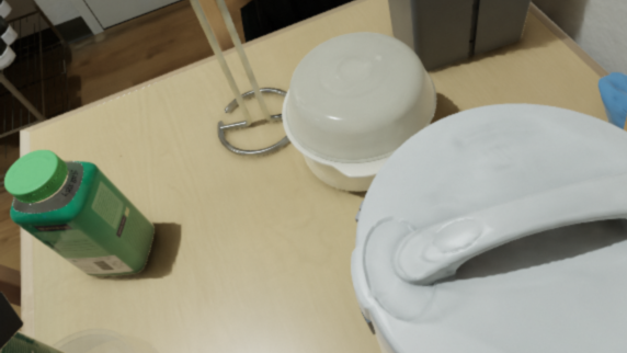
Q1. More than 30 cm wide: is that true of the large green bottle seen at x=68, y=216?
A1. No

Q2. Which is closer to where the photo was taken from, the white container seen at x=334, y=172 or the large green bottle seen at x=68, y=216?
A2. It's the large green bottle.

Q3. Any idea how far the white rice cooker seen at x=515, y=288 is from the white container seen at x=334, y=172?
A3. ~33.9 cm

